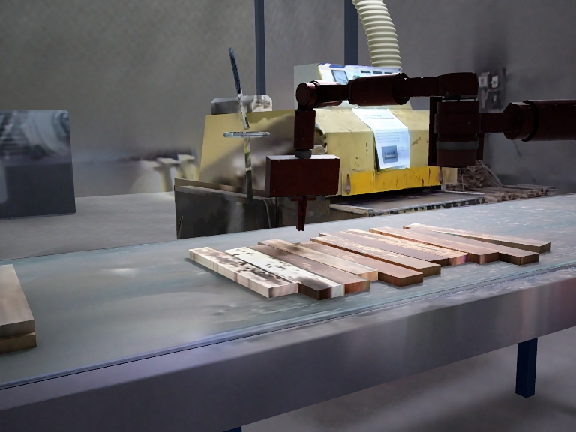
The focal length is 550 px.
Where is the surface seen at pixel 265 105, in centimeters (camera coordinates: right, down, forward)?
(-9.6, -46.5, 230.4)

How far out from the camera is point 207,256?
3.702 feet

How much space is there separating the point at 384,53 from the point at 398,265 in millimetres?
1767

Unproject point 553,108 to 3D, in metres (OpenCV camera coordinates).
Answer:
(0.458, -0.186, 0.948)

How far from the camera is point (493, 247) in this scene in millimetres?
1175

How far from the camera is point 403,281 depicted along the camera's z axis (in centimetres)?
94.9

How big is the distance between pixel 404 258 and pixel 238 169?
56.90 inches

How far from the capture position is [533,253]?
1105 millimetres

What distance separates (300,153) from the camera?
1211mm

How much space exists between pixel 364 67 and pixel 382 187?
52.1 centimetres

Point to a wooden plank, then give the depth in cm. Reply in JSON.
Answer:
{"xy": [311, 282], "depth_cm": 92.2}

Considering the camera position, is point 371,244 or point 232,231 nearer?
point 371,244

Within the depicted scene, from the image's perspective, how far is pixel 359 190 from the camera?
205.6 centimetres

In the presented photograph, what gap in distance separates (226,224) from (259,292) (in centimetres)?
150.6

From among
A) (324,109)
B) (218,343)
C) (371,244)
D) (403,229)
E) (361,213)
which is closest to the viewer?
(218,343)

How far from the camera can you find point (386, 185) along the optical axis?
2.14 metres

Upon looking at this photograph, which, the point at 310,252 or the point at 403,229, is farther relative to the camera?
the point at 403,229

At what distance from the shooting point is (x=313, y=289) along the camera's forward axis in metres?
0.89
